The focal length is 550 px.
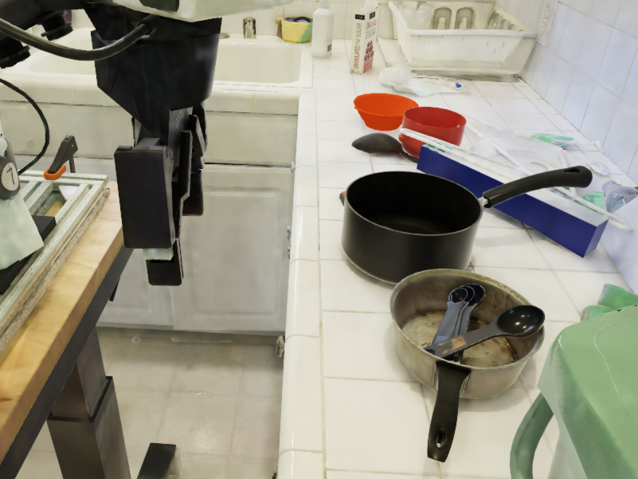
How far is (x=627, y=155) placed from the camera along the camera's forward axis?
3.564ft

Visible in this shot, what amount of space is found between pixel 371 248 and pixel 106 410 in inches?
20.88

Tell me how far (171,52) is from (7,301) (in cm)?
49.6

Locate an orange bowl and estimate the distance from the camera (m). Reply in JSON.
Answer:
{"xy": [369, 107], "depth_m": 1.266}

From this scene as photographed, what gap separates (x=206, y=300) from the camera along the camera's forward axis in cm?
175.8

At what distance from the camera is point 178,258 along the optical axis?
0.342 meters

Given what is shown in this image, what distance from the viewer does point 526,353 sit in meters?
0.610

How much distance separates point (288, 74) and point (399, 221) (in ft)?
3.810

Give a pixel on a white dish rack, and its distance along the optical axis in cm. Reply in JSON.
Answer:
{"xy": [415, 17], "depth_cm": 180.0}

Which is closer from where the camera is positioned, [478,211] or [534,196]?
[478,211]

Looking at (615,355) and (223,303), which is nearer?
(615,355)

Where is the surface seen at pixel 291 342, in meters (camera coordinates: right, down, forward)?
(-0.033, 0.118, 0.634)

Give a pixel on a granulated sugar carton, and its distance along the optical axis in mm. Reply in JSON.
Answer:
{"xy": [359, 65], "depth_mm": 1562}

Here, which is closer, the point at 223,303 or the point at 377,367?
the point at 377,367

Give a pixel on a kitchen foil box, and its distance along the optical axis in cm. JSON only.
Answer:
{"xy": [564, 222], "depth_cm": 82.7}

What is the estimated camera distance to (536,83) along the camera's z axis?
4.972 feet

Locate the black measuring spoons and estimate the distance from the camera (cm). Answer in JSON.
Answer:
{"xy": [457, 316], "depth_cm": 63.6}

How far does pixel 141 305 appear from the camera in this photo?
178.9 cm

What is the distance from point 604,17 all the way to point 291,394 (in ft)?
3.550

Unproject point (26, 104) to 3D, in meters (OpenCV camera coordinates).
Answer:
(-0.780, -0.359, 1.422)

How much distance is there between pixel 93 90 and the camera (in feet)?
4.554

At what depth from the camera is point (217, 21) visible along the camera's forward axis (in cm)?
31.2
